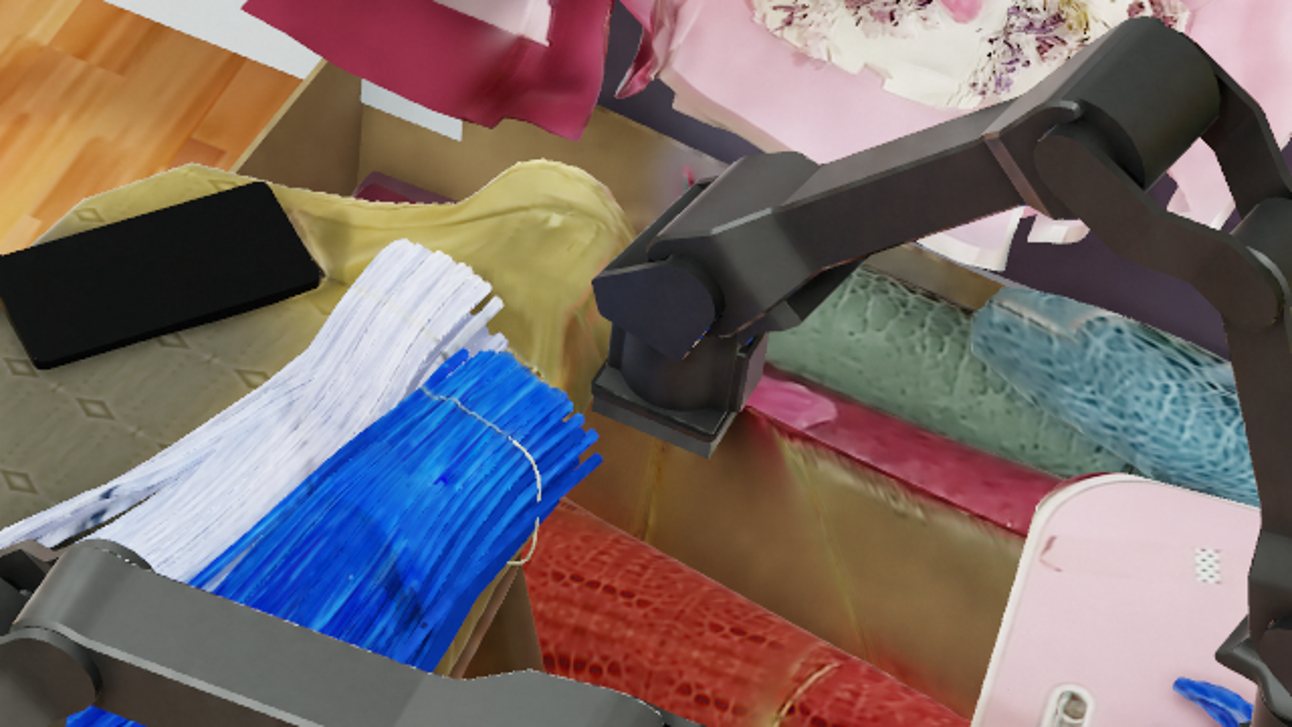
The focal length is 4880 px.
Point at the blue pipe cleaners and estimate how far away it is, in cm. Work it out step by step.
Position in the image: (400, 497)
Endpoints: (341, 446), (476, 598)
Size in pixels = √((476 - 341)² + (598 - 446)²) = 203 px
Physical size ≈ 9.4 cm
Depth = focal length × physical size / size in pixels = 4880 × 9.4 / 203 = 226.0 cm
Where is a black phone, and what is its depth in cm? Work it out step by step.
Position in the image: (128, 275)
Endpoints: (6, 318), (296, 233)
Size in pixels = √((296 - 6)² + (318 - 233)²) = 302 px
Physical size ≈ 15.1 cm
Depth = focal length × physical size / size in pixels = 4880 × 15.1 / 302 = 244.0 cm
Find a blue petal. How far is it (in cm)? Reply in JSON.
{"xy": [1242, 711], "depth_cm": 245.2}
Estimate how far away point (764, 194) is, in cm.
217.6
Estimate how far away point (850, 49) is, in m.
2.55
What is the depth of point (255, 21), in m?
2.84
